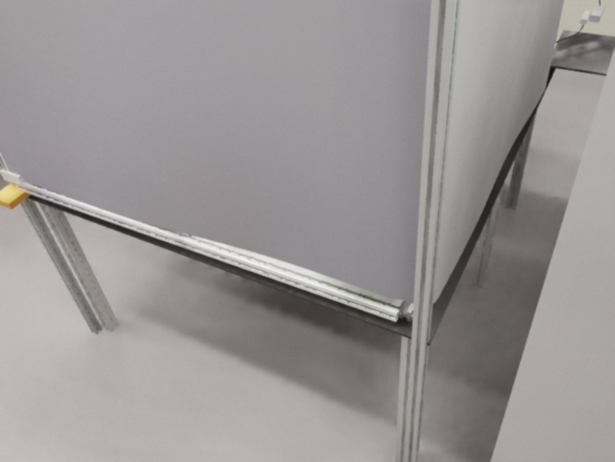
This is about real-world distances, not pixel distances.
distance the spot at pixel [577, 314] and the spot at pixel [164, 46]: ~0.9 m
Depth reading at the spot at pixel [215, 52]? ~1.0 m
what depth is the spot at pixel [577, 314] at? ~1.0 m
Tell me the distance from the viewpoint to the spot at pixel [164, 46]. ~1.1 m
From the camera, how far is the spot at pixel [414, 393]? ~1.3 m
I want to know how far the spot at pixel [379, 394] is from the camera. ~1.9 m
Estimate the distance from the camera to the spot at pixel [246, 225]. ~1.3 m
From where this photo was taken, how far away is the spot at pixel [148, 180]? ~1.3 m
